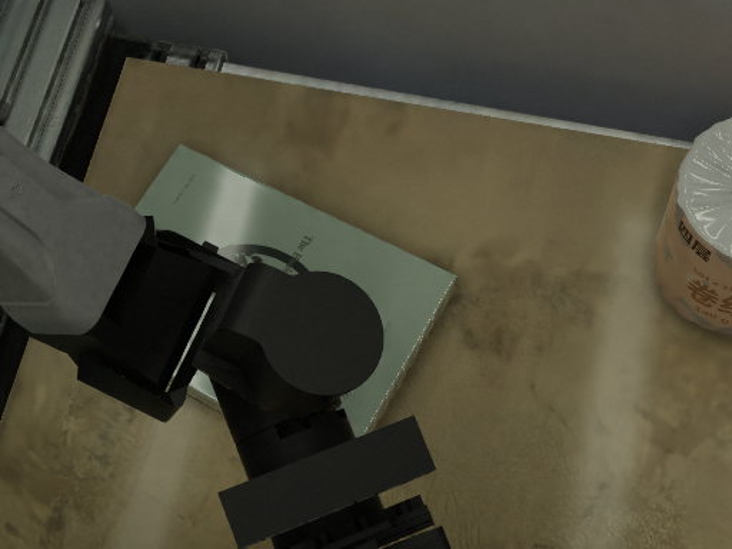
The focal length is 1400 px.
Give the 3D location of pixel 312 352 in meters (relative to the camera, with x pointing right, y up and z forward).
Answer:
(-0.023, -0.034, 0.613)

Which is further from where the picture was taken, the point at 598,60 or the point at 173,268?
the point at 598,60

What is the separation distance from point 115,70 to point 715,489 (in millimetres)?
521

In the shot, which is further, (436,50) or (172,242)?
(436,50)

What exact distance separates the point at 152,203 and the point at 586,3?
12.56 inches

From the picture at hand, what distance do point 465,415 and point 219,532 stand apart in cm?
17.2

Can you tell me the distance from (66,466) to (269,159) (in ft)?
0.837

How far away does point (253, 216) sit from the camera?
943 mm

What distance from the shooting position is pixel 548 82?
1.013 meters

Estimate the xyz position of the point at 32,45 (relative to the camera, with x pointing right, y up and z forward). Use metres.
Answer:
(-0.248, 0.170, 1.043)

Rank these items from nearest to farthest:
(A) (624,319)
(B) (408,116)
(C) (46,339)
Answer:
1. (C) (46,339)
2. (A) (624,319)
3. (B) (408,116)

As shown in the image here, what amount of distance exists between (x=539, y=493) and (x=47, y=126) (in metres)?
0.432

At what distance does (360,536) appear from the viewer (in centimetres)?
63.8

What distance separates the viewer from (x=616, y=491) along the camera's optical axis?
34.36 inches

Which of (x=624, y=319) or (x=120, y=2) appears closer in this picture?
(x=624, y=319)

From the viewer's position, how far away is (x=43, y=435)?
0.903 m

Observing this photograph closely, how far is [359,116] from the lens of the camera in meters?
0.999

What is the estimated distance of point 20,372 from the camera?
0.923 m

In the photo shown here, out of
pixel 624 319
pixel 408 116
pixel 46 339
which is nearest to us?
pixel 46 339

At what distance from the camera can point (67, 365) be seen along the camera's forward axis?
92.4cm

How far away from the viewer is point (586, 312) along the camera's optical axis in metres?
0.926

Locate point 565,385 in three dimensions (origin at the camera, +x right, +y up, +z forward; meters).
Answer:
(0.129, -0.071, 0.904)

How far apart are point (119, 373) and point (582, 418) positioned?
13.51 inches
